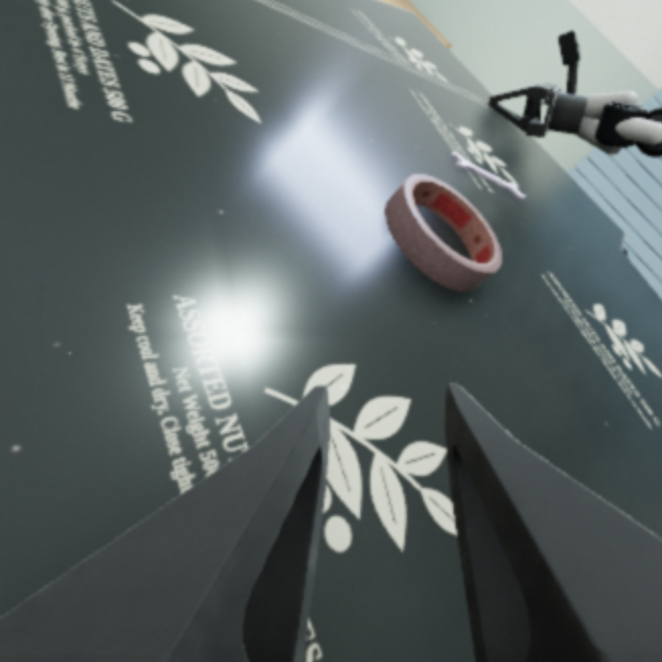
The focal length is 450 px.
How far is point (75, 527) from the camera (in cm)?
12.6
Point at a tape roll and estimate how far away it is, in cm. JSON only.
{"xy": [448, 203], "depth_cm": 37.2}
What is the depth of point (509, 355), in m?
0.316
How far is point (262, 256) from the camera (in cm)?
23.1
